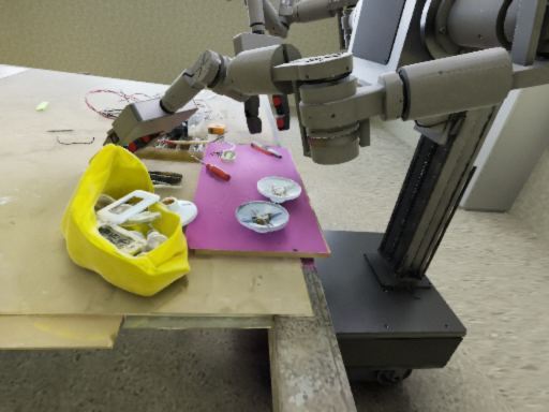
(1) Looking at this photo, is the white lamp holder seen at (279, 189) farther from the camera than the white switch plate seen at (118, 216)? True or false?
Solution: true
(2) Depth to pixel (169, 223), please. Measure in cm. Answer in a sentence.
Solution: I'd estimate 60.2 cm.
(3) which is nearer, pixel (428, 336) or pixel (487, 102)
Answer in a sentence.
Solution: Pixel (487, 102) is the nearer one.
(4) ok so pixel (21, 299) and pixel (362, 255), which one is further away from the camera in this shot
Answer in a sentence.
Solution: My answer is pixel (362, 255).
